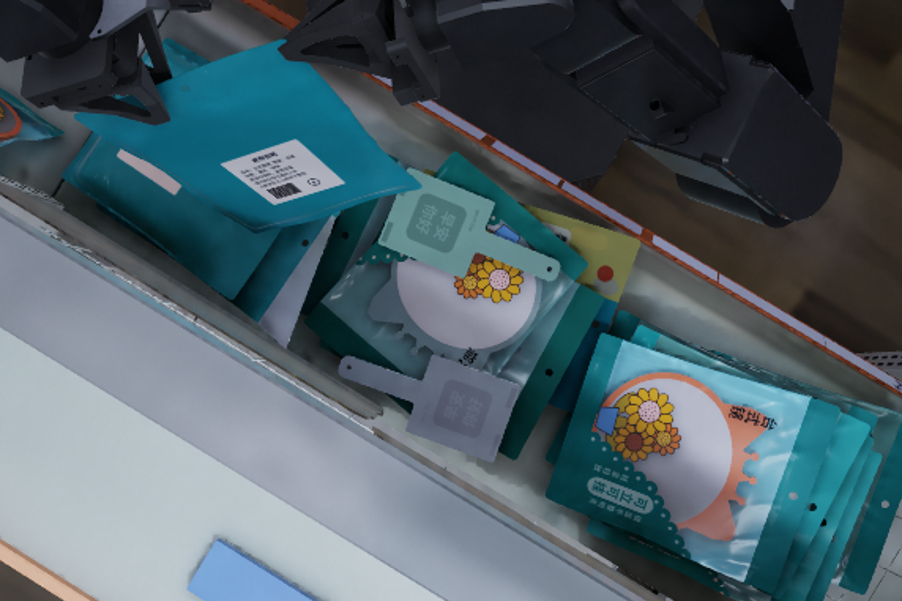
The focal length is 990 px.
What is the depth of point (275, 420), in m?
0.66
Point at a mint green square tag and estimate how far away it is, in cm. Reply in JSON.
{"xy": [451, 213], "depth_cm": 96.7}
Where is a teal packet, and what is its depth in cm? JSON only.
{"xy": [229, 150], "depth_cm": 77.9}
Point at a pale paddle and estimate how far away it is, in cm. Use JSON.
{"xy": [451, 418], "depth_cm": 97.2}
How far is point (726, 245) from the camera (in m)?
1.95
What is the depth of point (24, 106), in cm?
105.2
